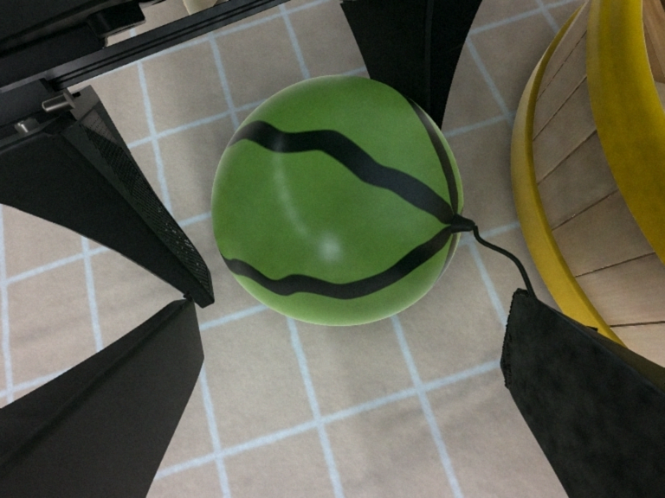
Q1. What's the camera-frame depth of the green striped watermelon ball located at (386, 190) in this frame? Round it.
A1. About 3 inches.

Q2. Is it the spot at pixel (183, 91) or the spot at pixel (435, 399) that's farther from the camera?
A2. The spot at pixel (183, 91).

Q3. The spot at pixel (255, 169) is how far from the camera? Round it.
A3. About 3 inches.

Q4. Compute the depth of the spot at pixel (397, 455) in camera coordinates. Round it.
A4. About 5 inches.

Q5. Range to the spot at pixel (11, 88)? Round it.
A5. About 3 inches.

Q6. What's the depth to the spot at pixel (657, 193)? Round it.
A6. About 3 inches.

